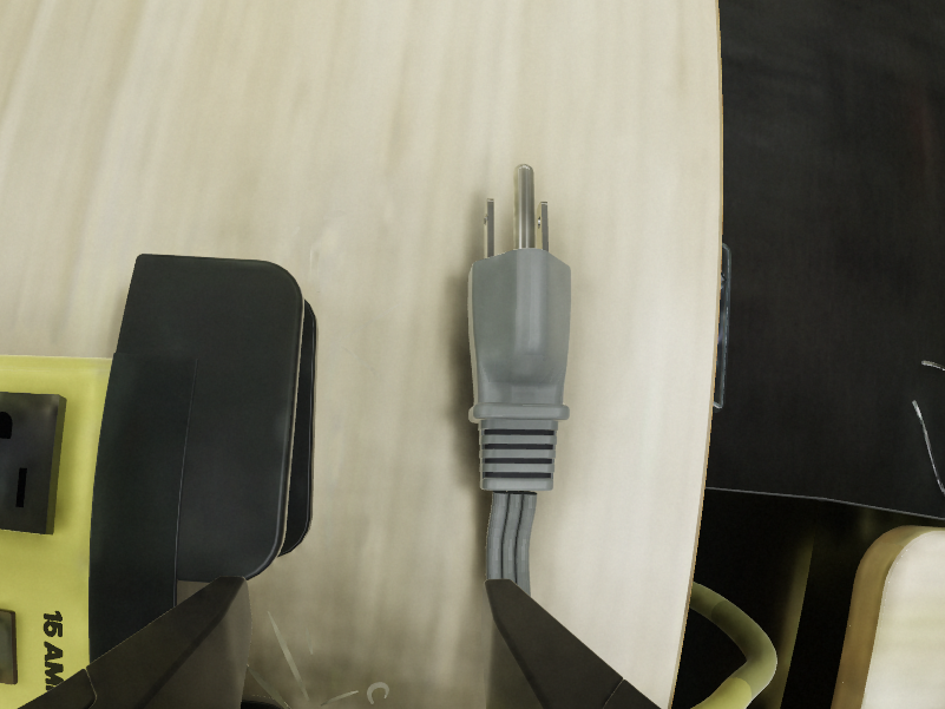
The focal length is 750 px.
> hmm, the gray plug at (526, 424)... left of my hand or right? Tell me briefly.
Looks like right.
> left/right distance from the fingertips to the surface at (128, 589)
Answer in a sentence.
I'd say 1.8 in left.
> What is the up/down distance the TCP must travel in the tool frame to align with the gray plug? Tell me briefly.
0.4 in up in the tool frame.
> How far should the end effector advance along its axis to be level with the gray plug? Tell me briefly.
Approximately 2.1 in.
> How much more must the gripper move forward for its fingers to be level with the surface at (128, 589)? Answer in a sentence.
It's 0.5 in.
